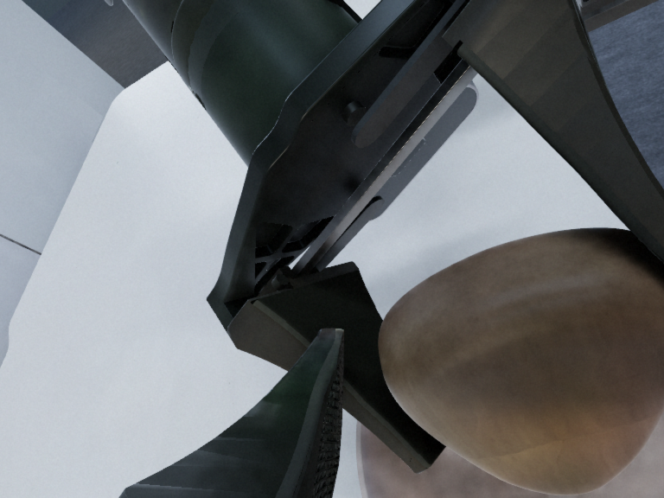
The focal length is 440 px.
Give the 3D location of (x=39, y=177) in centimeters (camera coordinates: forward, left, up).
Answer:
(71.2, 44.0, 10.8)

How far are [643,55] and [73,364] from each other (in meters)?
1.468

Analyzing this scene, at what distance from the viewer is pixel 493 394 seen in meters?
0.102

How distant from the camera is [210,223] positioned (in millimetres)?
470

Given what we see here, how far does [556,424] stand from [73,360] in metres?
0.493

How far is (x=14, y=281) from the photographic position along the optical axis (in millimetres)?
635

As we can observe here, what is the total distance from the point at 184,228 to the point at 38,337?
0.226 meters

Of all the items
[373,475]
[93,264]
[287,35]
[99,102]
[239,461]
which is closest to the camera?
[239,461]

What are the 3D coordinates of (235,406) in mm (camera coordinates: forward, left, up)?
(326, 68, -114)

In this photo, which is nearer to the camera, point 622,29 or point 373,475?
point 373,475

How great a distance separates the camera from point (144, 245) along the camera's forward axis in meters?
0.522

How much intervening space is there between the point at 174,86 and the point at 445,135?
65.6cm

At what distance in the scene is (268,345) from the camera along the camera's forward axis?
0.140 metres

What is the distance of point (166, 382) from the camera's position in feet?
1.250

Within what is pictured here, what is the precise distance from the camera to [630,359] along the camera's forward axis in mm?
94

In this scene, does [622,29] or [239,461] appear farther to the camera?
[622,29]

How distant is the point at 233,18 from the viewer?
0.127 m
